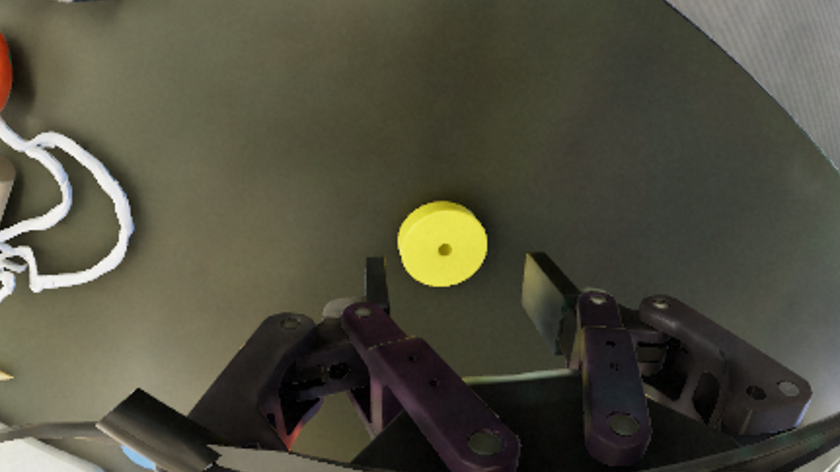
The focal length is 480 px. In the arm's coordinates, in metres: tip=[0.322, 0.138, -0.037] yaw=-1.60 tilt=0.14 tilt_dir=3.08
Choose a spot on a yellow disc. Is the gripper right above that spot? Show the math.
Yellow disc: pixel (437, 238)
Spot straight below the gripper: (448, 243)
Gap right in the picture ≈ -0.005 m
Gap up in the picture ≈ 0.003 m
Picture right, in the arm's axes = (cos(yaw), sin(yaw)) = (cos(-1.60), sin(-1.60)) = (-0.029, -1.000)
Picture up, in the arm's axes = (-sin(yaw), cos(yaw)) = (1.000, -0.029)
Move = gap right × picture right + gap up × picture up = -0.005 × (-0.029, -1.000) + 0.003 × (1.000, -0.029) = (0.003, 0.005) m
Target = tip + move = (0.322, 0.138) + (0.003, 0.005) = (0.325, 0.143) m
Length of the move = √(0.003² + 0.005²) = 0.006 m
Lined up (within 0.02 m)? 0.006 < 0.02, so yes
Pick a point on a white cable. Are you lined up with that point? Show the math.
White cable: pixel (98, 168)
Spot straight below the gripper: (448, 243)
Gap right in the picture ≈ -0.149 m
Gap up in the picture ≈ 0.035 m
Picture right, in the arm's axes = (cos(yaw), sin(yaw)) = (cos(-1.60), sin(-1.60)) = (-0.029, -1.000)
Picture up, in the arm's axes = (-sin(yaw), cos(yaw)) = (1.000, -0.029)
Move = gap right × picture right + gap up × picture up = -0.149 × (-0.029, -1.000) + 0.035 × (1.000, -0.029) = (0.039, 0.148) m
Target = tip + move = (0.322, 0.138) + (0.039, 0.148) = (0.361, 0.286) m
Length of the move = √(0.039² + 0.148²) = 0.153 m
Lined up (within 0.02 m)? 0.153 ≥ 0.02, so no
